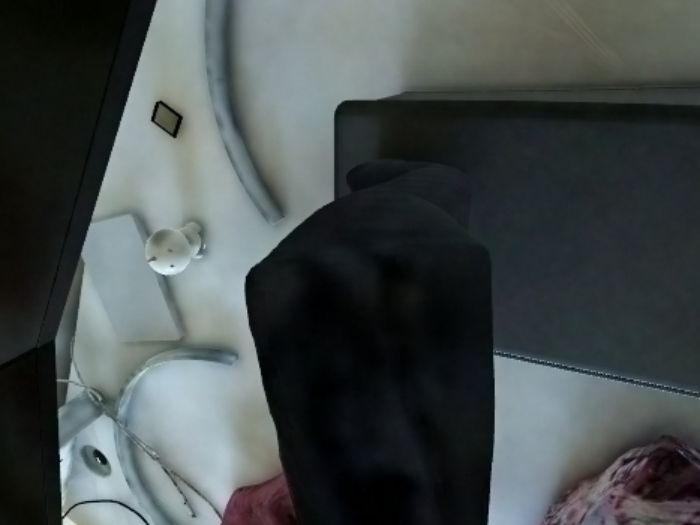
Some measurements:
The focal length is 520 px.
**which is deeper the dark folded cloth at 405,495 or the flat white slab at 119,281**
The flat white slab

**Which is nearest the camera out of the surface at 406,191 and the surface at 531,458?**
The surface at 406,191

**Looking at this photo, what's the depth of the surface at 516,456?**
50.7 cm

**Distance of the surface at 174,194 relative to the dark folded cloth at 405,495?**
51.5 cm

